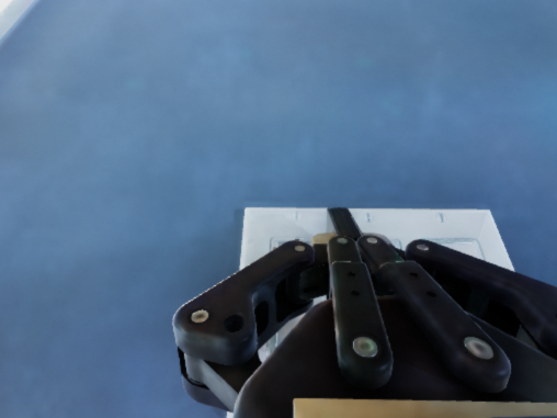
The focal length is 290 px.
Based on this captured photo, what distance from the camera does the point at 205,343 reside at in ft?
0.257

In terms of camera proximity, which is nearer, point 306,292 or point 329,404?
point 329,404

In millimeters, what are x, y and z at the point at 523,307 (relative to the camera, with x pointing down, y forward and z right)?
(30, 90, 74)

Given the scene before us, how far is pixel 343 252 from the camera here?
0.113 metres

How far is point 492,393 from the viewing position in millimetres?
65

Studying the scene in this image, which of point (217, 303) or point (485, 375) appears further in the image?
point (217, 303)

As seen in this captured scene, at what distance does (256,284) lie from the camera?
0.097 meters

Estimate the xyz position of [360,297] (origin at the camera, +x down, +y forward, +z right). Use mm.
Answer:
(25, 84, 23)

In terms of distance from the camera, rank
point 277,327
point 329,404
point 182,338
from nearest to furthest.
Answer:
1. point 329,404
2. point 182,338
3. point 277,327

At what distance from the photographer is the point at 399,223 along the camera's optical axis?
0.609 feet

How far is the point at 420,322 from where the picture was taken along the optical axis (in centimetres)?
8.0

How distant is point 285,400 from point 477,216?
17.9 cm

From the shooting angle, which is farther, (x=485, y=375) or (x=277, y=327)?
(x=277, y=327)

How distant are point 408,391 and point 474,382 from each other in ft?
0.046

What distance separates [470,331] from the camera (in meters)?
0.072

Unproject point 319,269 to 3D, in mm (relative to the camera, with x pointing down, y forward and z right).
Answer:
(24, 116, 16)

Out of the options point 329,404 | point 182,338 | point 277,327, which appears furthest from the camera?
point 277,327

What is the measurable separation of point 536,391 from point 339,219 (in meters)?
0.092

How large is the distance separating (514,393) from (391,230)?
12.3 cm

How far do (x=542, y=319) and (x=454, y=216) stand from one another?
4.53 inches

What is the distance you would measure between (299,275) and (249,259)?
0.219ft

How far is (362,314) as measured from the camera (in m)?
0.078

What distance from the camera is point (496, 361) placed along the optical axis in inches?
2.55
